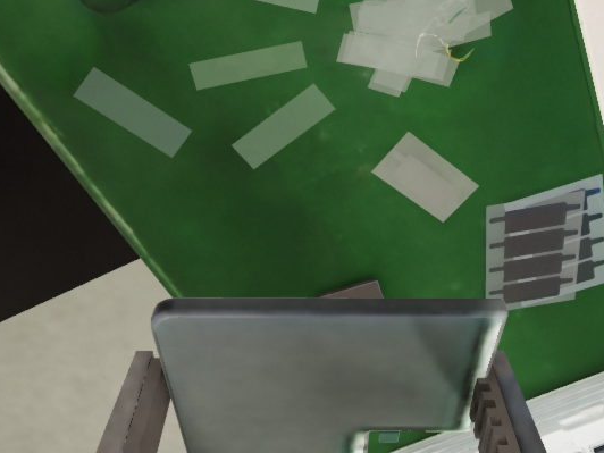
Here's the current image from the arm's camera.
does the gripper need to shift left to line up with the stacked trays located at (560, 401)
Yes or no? no
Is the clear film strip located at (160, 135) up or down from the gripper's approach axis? It's down in the gripper's frame.
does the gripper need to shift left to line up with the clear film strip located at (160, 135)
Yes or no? yes
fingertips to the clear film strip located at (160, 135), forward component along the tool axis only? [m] 0.219 m.
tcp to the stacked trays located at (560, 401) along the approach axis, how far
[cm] Around 23.4 cm to go.
